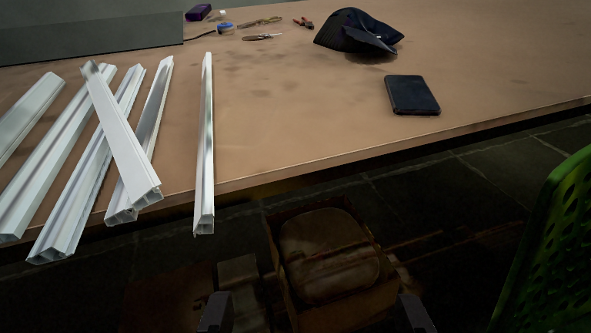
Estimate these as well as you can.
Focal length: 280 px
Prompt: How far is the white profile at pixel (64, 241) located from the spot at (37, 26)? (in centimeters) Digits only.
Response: 122.4

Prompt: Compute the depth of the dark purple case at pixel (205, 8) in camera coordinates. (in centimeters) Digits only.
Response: 105.9

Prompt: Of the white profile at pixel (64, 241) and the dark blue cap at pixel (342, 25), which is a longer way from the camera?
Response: dark blue cap

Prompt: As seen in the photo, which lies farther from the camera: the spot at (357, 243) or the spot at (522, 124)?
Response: spot at (357, 243)

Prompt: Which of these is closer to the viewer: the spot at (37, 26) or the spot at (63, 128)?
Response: spot at (63, 128)

